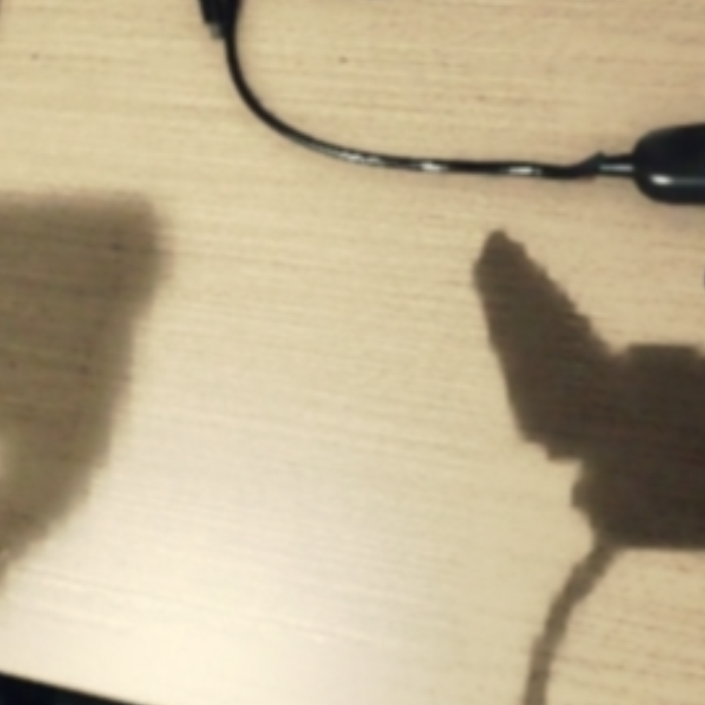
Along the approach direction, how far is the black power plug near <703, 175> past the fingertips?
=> Approx. 13cm.
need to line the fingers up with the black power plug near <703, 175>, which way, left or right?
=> Right.
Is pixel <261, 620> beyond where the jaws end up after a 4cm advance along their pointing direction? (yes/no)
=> Yes.
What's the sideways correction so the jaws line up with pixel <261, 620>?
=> Left: 1cm.
